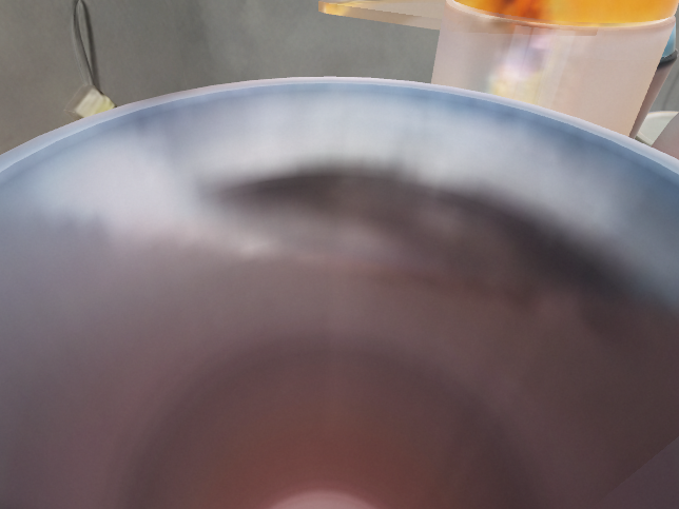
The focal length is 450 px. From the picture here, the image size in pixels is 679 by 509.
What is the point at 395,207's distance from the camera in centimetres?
8.0

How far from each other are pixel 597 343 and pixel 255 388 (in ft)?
0.228

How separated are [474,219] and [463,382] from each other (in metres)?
0.035

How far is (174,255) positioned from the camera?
0.072 meters

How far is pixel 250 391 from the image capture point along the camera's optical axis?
0.334 ft

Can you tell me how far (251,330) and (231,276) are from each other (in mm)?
15

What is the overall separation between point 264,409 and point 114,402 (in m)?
0.046

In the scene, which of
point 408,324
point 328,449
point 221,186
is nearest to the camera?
point 221,186

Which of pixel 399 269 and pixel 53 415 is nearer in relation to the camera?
pixel 53 415

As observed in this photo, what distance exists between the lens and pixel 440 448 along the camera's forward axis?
10.3cm

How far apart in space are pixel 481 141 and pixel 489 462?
0.060 m

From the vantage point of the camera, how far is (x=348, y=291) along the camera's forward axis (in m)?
0.093

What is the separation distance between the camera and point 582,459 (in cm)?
6.4

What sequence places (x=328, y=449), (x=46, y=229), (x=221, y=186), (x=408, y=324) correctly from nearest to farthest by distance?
(x=46, y=229), (x=221, y=186), (x=408, y=324), (x=328, y=449)

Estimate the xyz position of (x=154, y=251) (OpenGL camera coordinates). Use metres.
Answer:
(-0.028, 0.001, -0.069)

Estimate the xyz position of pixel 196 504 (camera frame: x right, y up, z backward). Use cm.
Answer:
(-3.1, -5.4, -9.9)

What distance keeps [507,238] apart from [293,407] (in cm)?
6.8

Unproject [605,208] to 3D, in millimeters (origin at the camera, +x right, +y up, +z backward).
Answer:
(34, 6, -58)

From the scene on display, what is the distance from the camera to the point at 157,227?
6.8cm

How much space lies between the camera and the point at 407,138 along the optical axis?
0.073 metres

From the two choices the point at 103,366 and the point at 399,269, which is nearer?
the point at 103,366

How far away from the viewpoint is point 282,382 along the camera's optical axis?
0.346 feet
